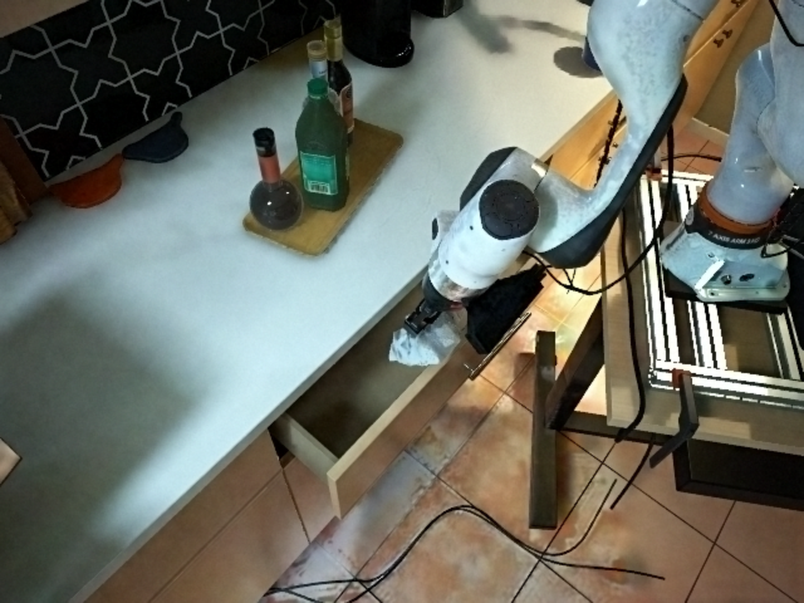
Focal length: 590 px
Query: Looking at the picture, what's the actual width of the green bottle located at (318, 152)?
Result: around 8.2 cm
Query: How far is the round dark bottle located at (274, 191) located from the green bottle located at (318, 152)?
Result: around 9.8 cm
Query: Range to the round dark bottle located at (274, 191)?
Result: around 97.3 cm
